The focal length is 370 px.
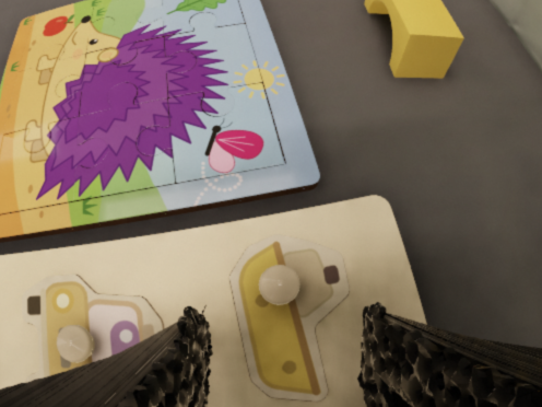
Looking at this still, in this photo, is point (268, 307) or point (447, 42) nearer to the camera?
point (268, 307)

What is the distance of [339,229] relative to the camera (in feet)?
0.416

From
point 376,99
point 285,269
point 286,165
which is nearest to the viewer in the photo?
point 285,269

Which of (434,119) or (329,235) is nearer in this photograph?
(329,235)

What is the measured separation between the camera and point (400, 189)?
0.464 ft

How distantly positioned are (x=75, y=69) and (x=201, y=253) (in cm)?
11.1

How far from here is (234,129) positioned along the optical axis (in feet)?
0.468

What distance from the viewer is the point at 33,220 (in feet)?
0.406

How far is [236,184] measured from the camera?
13.3 cm

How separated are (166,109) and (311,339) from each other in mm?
104

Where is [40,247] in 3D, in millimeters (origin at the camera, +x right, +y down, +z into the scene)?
(-89, 19, 125)

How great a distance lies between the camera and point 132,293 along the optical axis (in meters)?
0.115

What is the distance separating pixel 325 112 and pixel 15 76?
15.7cm

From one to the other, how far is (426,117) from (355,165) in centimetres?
4.5

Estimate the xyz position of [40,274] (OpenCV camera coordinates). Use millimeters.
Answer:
(-82, 27, 115)

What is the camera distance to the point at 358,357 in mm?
110

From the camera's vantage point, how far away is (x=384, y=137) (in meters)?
0.151
